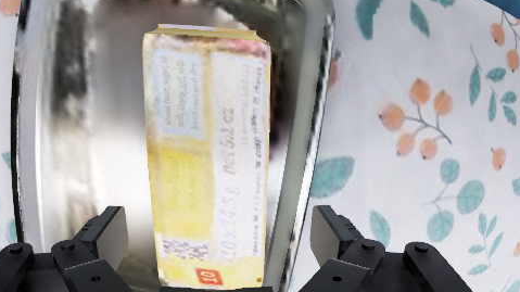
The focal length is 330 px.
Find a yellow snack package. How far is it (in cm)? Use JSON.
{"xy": [219, 232], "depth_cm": 19.9}
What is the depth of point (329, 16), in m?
0.188
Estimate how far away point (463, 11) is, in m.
0.203
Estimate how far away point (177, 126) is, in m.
0.187
